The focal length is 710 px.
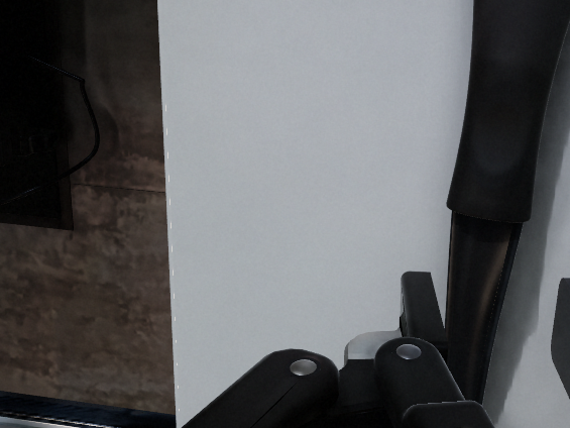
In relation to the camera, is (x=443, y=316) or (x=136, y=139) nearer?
(x=443, y=316)

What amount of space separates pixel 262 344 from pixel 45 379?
1260 millimetres

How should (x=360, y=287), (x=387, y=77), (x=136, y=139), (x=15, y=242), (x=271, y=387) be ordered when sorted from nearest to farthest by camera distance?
(x=271, y=387) → (x=387, y=77) → (x=360, y=287) → (x=136, y=139) → (x=15, y=242)

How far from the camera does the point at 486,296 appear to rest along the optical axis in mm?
206

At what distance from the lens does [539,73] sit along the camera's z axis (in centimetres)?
18.1

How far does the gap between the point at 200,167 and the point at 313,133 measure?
0.04 m

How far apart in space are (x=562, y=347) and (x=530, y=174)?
5.1 centimetres

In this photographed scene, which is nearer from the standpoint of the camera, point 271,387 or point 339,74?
point 271,387

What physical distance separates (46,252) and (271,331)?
1.14 m

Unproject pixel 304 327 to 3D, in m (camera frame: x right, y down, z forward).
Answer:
(0.007, 0.040, 0.253)

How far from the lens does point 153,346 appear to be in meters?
1.33

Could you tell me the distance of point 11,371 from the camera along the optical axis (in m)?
1.42

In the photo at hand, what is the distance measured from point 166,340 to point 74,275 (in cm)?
20.0

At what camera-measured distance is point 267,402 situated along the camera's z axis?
0.362 ft

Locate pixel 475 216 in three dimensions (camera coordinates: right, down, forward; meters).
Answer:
(0.052, 0.001, 0.192)

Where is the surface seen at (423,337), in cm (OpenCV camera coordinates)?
(2.6, 2.3, 13.3)

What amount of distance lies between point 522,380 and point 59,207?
113.9cm

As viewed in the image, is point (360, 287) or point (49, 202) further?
point (49, 202)

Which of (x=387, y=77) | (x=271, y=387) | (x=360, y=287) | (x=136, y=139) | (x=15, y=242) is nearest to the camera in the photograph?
(x=271, y=387)

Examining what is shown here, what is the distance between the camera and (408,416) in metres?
0.10

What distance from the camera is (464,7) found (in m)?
0.21

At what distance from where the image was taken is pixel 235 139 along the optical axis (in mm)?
237

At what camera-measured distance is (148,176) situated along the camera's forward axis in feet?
4.01
